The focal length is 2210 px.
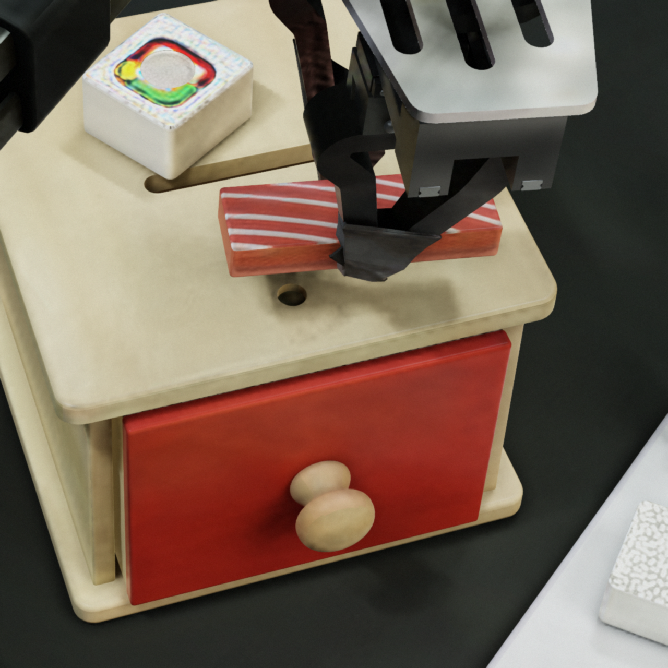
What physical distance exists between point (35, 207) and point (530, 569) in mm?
197

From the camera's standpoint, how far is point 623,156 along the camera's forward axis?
2.718 feet

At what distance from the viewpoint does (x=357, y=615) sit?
691 millimetres

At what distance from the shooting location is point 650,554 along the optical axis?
2.221 ft

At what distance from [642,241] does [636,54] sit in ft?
0.328

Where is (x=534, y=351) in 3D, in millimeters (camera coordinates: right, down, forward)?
(69, 6, 764)

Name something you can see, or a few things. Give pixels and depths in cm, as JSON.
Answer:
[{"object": "white sushi slice", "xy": [164, 99], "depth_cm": 64.6}]

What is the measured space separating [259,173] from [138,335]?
7.3 cm

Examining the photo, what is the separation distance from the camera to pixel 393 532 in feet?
2.268

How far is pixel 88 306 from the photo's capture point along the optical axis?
2.040 ft

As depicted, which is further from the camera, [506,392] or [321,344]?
[506,392]

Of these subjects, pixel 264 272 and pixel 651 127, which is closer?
pixel 264 272

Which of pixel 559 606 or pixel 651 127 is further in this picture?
pixel 651 127

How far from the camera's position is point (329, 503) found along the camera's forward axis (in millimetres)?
636

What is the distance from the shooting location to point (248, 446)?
0.632 metres

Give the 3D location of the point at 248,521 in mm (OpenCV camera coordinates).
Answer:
(-26, 56, 660)

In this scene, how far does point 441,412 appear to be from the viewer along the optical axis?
650 millimetres

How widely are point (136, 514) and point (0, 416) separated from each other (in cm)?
11.1
